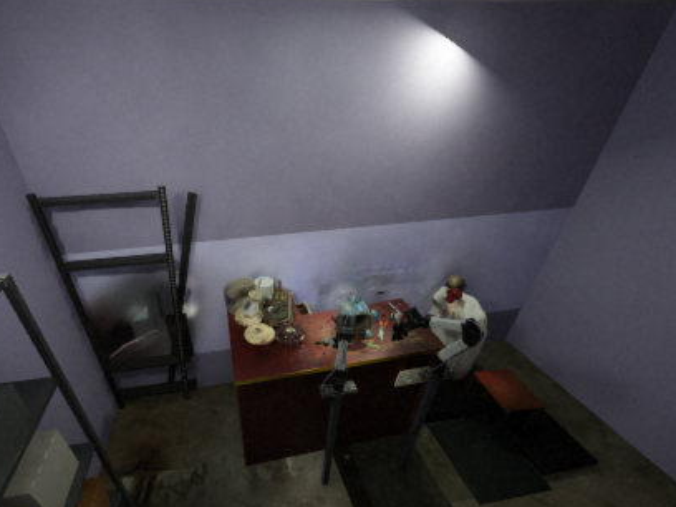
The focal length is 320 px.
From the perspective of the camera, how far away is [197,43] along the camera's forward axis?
1.84m

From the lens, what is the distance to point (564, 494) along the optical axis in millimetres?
2504

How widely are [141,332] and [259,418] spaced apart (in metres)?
1.27

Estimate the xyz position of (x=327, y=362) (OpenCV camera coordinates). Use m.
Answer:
(-0.082, 0.694, 1.977)

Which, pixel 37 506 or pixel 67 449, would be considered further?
pixel 67 449

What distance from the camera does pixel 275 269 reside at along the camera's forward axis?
8.543 feet

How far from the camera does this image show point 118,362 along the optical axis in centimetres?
236.2

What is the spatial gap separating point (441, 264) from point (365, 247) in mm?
823

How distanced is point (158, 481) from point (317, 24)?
3239mm

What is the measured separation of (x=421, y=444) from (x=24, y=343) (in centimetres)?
295.1

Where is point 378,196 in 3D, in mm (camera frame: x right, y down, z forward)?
(263, -411, 2684)

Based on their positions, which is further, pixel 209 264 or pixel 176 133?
pixel 209 264

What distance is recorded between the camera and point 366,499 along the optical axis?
217.7 cm

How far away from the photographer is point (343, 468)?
2.35m

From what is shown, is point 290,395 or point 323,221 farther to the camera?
point 323,221

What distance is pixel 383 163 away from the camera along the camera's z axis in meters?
2.58

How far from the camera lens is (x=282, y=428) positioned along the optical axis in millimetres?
2160
